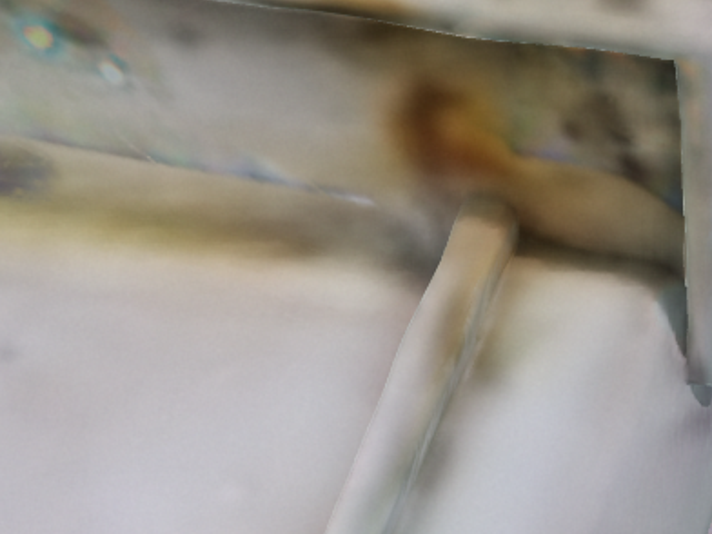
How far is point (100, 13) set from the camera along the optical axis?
0.366m

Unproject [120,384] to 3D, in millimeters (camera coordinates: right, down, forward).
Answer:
(-30, 15, 368)

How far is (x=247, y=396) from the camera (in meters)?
0.364

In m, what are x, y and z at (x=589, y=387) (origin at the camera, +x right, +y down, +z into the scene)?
(0.028, 0.014, 0.346)

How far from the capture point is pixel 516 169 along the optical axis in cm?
35.9

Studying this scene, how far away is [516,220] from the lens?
36.3 cm

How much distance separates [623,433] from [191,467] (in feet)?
0.177

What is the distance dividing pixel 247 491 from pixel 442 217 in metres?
0.044

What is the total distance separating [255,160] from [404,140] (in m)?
0.022

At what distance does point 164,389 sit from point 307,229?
0.097 ft

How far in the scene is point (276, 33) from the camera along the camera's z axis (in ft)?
1.173

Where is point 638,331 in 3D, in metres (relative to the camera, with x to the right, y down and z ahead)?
(0.035, 0.008, 0.354)

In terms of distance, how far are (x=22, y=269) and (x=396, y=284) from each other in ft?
0.169

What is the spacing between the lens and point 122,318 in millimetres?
377

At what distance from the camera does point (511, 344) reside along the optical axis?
0.352 m

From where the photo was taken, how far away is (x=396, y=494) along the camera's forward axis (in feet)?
1.086

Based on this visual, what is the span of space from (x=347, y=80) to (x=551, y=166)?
2.7 cm

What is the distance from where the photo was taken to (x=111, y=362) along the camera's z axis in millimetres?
371
